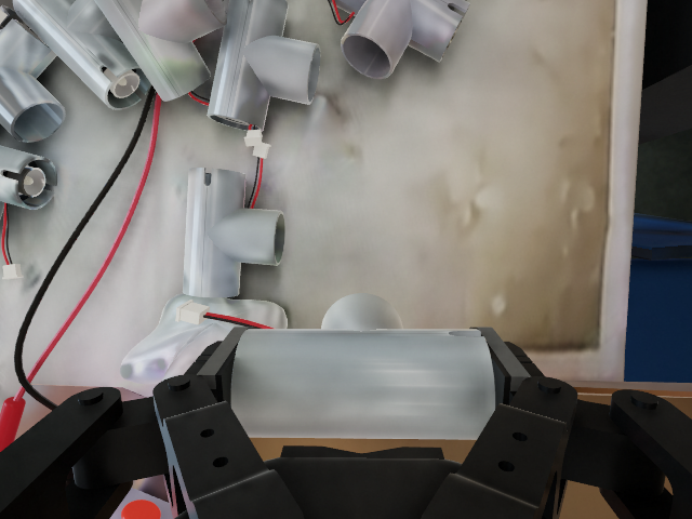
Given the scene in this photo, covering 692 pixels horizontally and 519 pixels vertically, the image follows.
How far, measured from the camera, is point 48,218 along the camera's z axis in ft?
0.908

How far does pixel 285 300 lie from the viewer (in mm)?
274

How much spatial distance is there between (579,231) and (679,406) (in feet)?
0.417

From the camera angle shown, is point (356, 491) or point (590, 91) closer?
point (356, 491)

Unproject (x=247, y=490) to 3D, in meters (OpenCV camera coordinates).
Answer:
(-0.014, 0.033, 0.060)

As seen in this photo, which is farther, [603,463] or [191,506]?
[603,463]

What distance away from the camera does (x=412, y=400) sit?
11.6 centimetres

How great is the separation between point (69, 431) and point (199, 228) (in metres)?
0.164

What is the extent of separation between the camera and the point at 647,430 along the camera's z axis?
0.084m

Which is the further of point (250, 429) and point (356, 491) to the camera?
point (250, 429)

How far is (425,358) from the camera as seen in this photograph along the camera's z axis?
0.120 meters

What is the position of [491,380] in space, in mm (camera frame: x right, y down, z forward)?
(40, 33, 116)

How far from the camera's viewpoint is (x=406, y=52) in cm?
26.0

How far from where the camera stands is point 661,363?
44.8 cm

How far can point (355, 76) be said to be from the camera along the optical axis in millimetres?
263

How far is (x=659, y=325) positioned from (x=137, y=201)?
0.502m

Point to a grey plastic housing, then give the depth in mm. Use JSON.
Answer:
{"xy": [429, 383], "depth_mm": 117}

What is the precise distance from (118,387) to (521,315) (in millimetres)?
265
